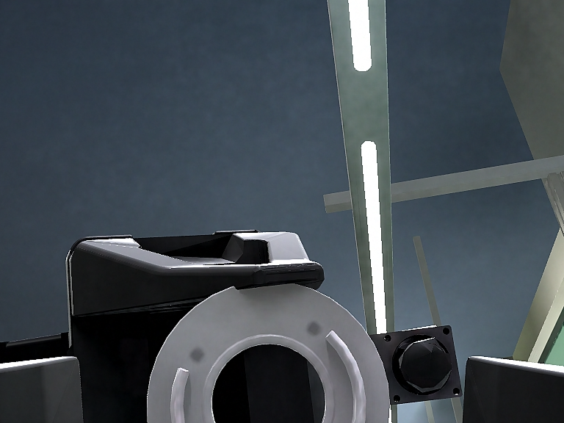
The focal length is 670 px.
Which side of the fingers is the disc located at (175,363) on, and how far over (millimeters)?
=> left 19
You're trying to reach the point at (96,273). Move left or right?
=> left
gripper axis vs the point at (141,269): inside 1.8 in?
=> yes
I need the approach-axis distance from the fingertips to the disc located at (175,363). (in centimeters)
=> 1.5
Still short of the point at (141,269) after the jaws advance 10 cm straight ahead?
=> no
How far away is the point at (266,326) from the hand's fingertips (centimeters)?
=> 1.9
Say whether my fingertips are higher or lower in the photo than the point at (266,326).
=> lower
